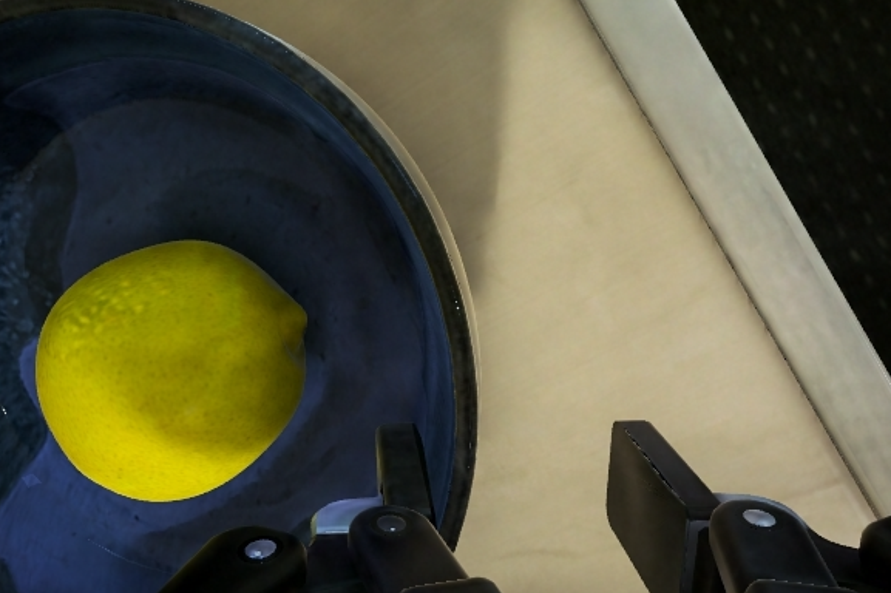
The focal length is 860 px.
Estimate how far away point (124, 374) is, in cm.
19.8
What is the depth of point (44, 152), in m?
0.246
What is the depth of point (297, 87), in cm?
17.9
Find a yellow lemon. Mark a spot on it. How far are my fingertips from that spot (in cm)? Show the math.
Where the fingertips would meet: pixel (510, 463), depth ≈ 17.0 cm
Yellow lemon: pixel (181, 376), depth ≈ 19.7 cm
Forward = object depth - fingertip depth = 19.7 - 17.0 = 2.7 cm
Right of the fingertips ≈ -7.0 cm
Down from the fingertips ≈ -1.5 cm
Straight-line distance = √(forward² + right² + down²) = √(2.7² + (-7.0)² + (-1.5)²) = 7.7 cm
